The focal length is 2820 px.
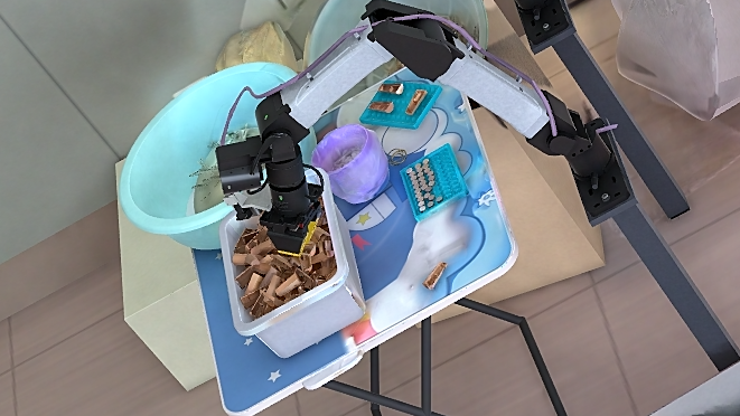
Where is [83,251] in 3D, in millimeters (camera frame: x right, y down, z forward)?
(-587, 88, 5769)

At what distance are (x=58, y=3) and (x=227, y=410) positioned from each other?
1.244 meters

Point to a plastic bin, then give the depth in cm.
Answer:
(329,305), 437.7 cm

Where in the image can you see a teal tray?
[439, 161]

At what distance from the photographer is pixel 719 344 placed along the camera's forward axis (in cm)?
458.8

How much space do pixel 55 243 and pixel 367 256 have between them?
1.392 meters

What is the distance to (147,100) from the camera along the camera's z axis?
5553mm

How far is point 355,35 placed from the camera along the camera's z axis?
13.507 ft

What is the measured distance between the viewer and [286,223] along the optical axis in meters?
4.259

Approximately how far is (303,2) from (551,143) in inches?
51.82

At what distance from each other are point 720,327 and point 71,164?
1589 millimetres

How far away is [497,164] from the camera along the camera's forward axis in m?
4.867

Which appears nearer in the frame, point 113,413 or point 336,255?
point 336,255

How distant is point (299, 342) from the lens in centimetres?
442.0

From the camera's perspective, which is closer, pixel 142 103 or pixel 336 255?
pixel 336 255

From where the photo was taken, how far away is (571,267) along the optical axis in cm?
503.6

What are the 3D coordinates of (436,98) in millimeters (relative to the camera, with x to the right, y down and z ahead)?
(110, -181, 4689)

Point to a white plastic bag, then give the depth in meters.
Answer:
(714, 36), 4.914 meters

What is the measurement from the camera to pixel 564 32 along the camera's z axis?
4626 mm
